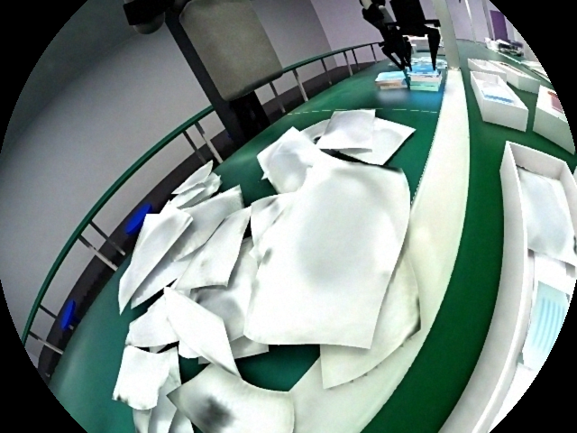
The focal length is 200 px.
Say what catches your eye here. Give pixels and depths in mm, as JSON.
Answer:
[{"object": "white packet", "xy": [341, 267], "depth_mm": 89}]

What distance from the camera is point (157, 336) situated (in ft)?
0.370

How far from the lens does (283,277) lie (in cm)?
9.0

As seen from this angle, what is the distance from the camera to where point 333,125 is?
0.679 ft

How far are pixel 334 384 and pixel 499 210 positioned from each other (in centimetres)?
15.9

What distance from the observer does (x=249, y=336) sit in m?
0.078

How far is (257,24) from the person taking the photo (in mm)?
334

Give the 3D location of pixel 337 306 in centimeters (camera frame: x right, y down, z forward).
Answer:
(2.1, 3.9, 8.1)

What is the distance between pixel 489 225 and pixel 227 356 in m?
0.177

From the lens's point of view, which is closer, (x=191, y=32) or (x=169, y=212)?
(x=169, y=212)

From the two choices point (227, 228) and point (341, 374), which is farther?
point (227, 228)

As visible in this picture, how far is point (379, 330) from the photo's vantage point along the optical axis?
78mm

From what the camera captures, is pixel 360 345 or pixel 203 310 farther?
pixel 203 310

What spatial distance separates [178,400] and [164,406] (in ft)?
0.051

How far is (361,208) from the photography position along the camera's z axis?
0.344 feet

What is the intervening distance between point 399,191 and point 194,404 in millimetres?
175

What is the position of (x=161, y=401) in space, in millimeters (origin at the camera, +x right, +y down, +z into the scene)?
(-81, 118, 72)

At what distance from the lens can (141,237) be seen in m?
0.203
